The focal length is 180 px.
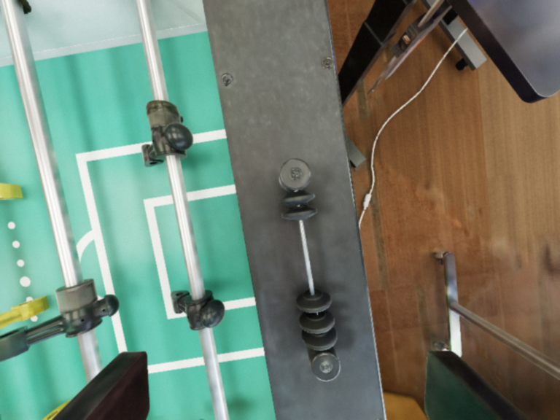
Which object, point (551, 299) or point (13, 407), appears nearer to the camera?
point (13, 407)

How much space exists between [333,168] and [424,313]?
54.26 inches

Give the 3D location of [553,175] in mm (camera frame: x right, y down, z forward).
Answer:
(1553, -197, 1036)

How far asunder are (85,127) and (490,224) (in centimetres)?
171.7

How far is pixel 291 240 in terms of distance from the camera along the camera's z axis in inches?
7.20

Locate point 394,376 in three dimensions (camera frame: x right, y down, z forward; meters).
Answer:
(0.696, 1.010, 1.106)

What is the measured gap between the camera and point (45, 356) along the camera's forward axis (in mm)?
311

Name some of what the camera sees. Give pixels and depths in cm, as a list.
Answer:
- score bead (318, 320): 15.9 cm
- foosball rod (171, 138): 19.2 cm
- white cable (368, 197): 102.1 cm

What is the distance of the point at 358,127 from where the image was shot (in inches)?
40.00

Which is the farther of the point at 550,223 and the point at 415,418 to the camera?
the point at 550,223

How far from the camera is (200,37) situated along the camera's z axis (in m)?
0.284

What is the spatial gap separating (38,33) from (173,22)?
180 millimetres

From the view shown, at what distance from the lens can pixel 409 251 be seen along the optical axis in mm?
1059

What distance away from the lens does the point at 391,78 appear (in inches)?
39.41

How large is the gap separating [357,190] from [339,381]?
97.2 centimetres

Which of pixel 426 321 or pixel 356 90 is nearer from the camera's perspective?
pixel 356 90

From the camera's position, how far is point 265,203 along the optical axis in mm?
181

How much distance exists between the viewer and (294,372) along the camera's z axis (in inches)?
7.49
